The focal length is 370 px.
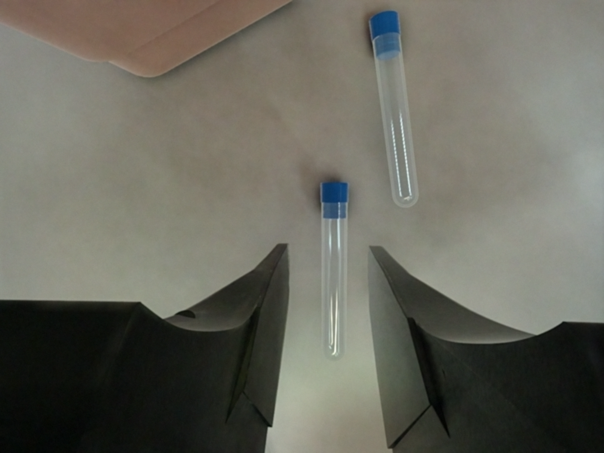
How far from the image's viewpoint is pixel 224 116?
0.181 m

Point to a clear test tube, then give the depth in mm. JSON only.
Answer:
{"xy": [333, 248], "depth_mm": 169}

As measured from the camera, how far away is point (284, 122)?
7.05 inches

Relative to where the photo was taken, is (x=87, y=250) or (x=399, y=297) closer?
(x=399, y=297)

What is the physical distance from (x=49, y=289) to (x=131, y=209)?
64 millimetres

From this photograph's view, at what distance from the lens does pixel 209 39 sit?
6.47 inches

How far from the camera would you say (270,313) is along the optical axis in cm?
10.2

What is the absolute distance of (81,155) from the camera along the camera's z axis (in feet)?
0.619

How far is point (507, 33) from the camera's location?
168mm

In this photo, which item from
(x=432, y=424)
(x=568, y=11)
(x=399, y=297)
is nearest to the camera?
(x=432, y=424)

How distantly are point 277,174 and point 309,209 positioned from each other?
2.3 centimetres

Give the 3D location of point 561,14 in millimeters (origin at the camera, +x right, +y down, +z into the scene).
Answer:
(116, -95, 165)

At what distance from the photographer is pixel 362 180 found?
17.8cm

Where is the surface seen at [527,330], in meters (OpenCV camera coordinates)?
(0.108, 0.050, 0.177)

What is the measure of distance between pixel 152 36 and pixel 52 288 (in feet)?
0.466

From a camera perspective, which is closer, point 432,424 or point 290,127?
point 432,424

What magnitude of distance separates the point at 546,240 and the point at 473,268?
3.5cm

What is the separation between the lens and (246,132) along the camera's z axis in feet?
0.594
